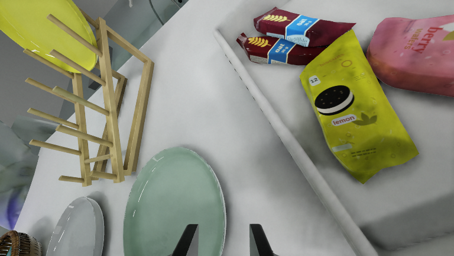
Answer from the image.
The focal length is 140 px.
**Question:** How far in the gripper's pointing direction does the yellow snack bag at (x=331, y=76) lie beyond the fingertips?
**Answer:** 2.4cm.

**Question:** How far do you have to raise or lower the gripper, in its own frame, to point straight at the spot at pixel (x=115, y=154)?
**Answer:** Up by 4.7cm.

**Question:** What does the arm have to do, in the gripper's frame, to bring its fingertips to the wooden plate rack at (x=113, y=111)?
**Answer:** Left by 20.5cm, then up by 12.6cm, then forward by 14.6cm.

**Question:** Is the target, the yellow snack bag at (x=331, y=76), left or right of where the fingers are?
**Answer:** Right.

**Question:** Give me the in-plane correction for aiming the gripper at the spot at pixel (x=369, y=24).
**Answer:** Right by 15.8cm, then up by 19.3cm.

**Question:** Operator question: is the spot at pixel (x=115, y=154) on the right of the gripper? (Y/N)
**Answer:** N.

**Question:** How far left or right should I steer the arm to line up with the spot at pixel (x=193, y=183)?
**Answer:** Left by 4.5cm.

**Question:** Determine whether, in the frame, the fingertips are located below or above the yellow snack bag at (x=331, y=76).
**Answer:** Below.

